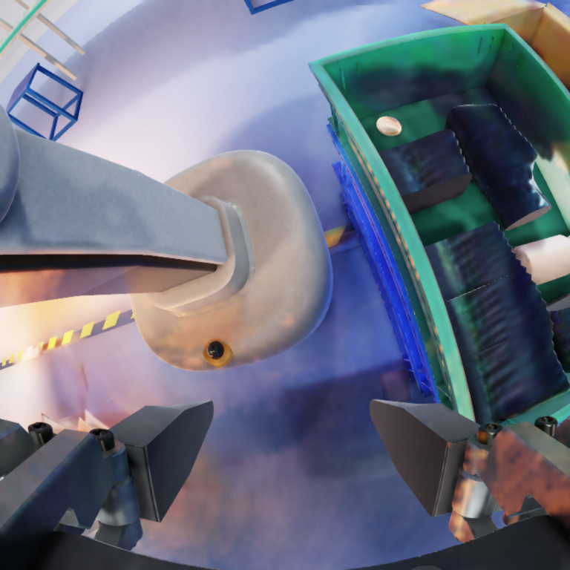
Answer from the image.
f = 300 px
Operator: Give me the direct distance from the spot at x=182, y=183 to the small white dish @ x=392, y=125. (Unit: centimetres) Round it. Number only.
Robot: 53
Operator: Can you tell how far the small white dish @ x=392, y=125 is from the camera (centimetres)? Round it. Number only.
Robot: 50
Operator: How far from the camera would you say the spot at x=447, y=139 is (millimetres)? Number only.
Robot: 368
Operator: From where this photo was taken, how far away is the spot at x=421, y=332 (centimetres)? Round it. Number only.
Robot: 43
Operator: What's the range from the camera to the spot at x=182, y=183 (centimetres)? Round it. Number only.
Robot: 72
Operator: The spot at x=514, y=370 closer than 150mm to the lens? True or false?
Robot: false
